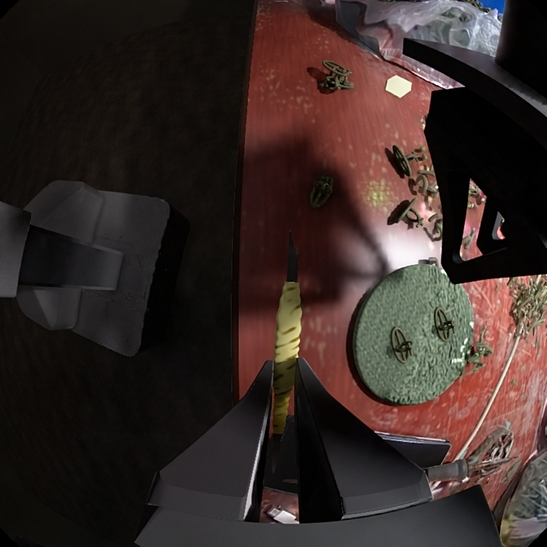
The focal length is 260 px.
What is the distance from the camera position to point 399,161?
0.186 metres

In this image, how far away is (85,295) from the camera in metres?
0.692

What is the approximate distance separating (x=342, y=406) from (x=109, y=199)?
91.3 centimetres

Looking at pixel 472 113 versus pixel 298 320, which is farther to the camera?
pixel 298 320

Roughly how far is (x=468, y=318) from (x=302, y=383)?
175 mm

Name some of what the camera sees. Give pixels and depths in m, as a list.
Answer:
- white cable [511, 355]: 0.168 m
- yellow handled knife [288, 319]: 0.101 m
- small cream paper label [397, 85]: 0.194 m
- grey metal ring [483, 440]: 0.157 m
- soldering iron [450, 471]: 0.140 m

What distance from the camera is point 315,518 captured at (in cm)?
4.4

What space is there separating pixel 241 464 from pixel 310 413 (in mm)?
27

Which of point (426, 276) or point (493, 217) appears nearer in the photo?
point (493, 217)

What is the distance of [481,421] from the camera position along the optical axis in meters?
0.163

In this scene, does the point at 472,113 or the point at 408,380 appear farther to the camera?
the point at 408,380

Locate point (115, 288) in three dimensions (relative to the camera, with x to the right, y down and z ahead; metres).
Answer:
(-0.491, 0.048, 0.697)

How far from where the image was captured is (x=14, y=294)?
1.000ft

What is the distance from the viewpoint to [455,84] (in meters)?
0.180

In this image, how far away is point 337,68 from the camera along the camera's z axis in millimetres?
177

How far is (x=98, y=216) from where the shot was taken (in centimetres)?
71.0

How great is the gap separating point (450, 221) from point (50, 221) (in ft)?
2.770

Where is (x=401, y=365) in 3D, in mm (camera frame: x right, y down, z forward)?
(95, 69, 167)
